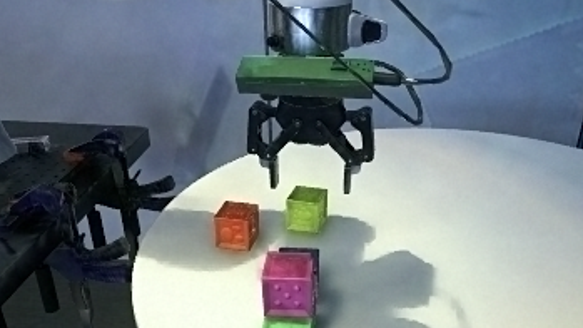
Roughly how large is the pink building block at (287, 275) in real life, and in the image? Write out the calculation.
Physical span ≈ 7.3 cm
Edges: (287, 252), (287, 317)
Apparent span = 317 - 252 = 65 px
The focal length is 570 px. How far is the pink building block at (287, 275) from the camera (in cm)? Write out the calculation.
Depth = focal length × physical span / apparent span = 570 × 7.3 / 65 = 64.0 cm
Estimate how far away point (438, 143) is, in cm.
123.3
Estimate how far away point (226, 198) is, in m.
1.004
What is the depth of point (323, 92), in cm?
54.3
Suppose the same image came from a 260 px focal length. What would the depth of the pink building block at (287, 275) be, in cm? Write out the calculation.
Depth = focal length × physical span / apparent span = 260 × 7.3 / 65 = 29.2 cm
